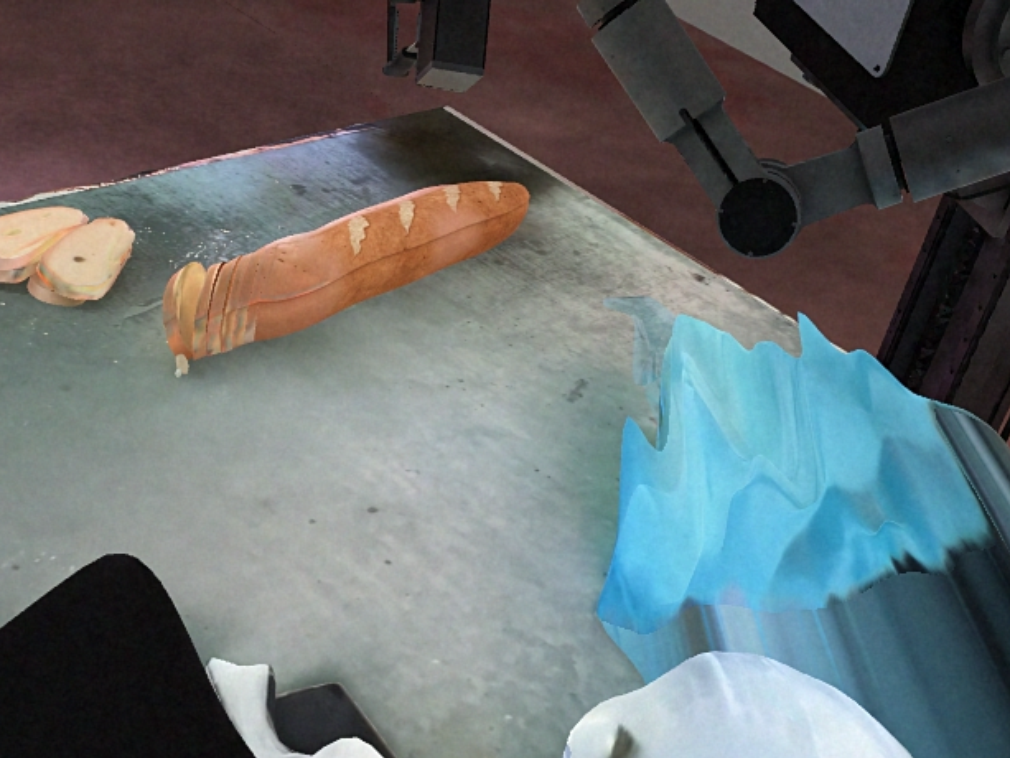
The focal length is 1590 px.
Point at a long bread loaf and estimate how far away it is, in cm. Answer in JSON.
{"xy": [313, 261], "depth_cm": 147.2}
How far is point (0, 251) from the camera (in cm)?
142.3
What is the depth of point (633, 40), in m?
1.13
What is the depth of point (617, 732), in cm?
101.2
